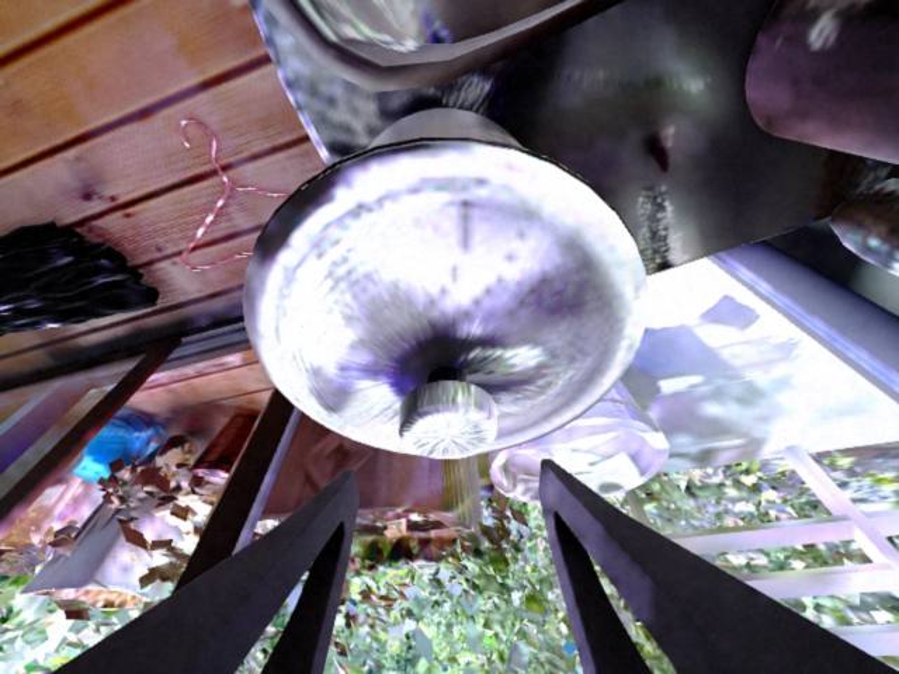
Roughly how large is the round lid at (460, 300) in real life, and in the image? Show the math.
Actual size: about 17.0 cm
Edge pixels: (243, 300), (648, 300)
Size in pixels = 648 - 243 = 405 px
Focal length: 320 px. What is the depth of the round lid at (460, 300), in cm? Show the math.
Distance = focal length * actual size / size in pixels = 320 * 17.0 / 405 = 13.4 cm
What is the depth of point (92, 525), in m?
0.888
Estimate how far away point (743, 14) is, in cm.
21.5
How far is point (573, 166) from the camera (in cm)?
27.3
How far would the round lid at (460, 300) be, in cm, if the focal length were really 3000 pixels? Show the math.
Distance = focal length * actual size / size in pixels = 3000 * 17.0 / 405 = 125.9 cm
